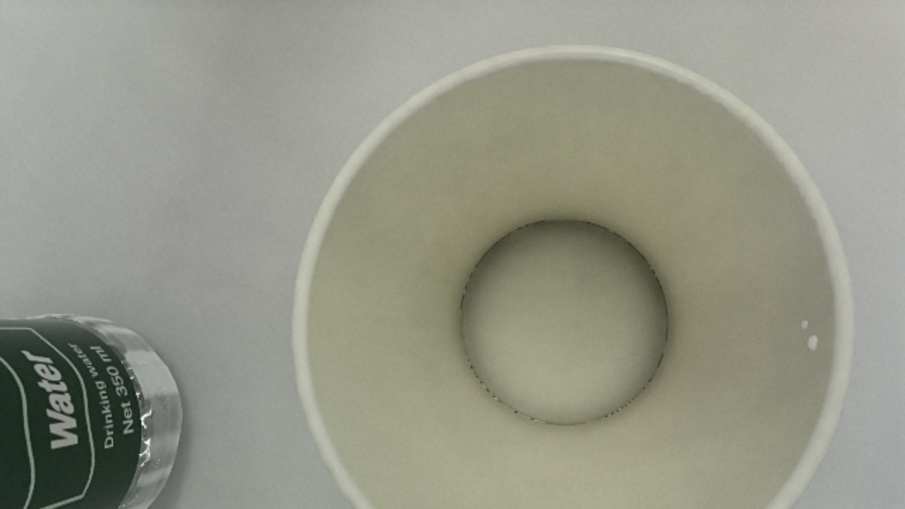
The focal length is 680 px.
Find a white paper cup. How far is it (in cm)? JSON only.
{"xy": [627, 226], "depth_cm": 15.7}
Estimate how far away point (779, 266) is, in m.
0.101
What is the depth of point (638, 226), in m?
0.152
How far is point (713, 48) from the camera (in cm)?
17.8
